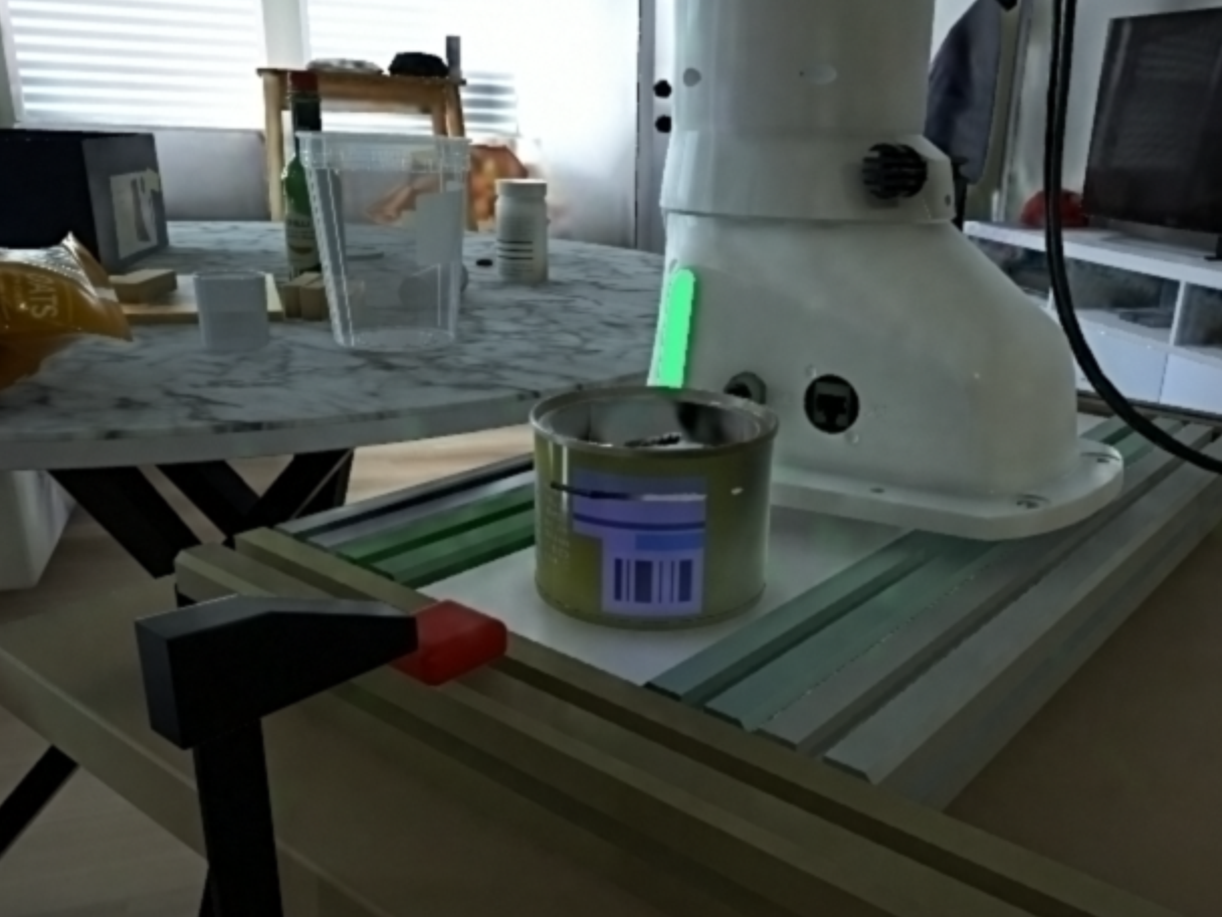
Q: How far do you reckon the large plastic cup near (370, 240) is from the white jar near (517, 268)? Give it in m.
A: 0.340
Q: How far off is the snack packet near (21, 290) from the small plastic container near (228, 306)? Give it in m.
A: 0.161
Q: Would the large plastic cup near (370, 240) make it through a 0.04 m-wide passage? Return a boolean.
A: false
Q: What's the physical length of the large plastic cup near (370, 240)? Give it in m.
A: 0.141
